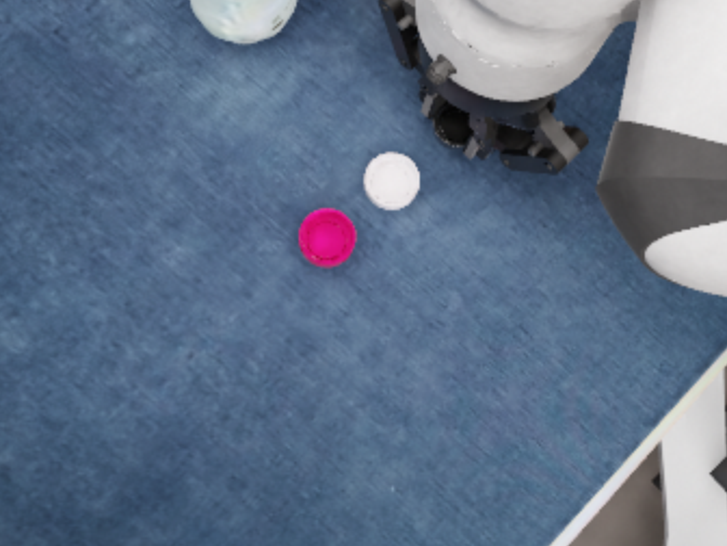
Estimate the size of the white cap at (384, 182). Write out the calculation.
Actual size ≈ 3.3 cm
Endpoints: (363, 182), (419, 182)
Apparent size = 419 - 363 = 56 px
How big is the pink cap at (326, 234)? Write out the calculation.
Actual size ≈ 3.4 cm
Endpoints: (326, 208), (326, 265)
Apparent size = 265 - 208 = 57 px
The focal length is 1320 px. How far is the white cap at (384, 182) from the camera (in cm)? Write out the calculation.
Depth = focal length · actual size / apparent size = 1320 · 3.3 / 56 = 77.8 cm
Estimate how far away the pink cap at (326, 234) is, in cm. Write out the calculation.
Depth = focal length · actual size / apparent size = 1320 · 3.4 / 57 = 78.7 cm
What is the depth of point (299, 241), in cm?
75.9
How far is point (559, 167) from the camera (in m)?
0.671
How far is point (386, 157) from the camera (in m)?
0.778
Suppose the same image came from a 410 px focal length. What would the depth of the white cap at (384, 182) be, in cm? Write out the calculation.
Depth = focal length · actual size / apparent size = 410 · 3.3 / 56 = 24.2 cm
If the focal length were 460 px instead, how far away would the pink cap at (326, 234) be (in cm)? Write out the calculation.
Depth = focal length · actual size / apparent size = 460 · 3.4 / 57 = 27.4 cm
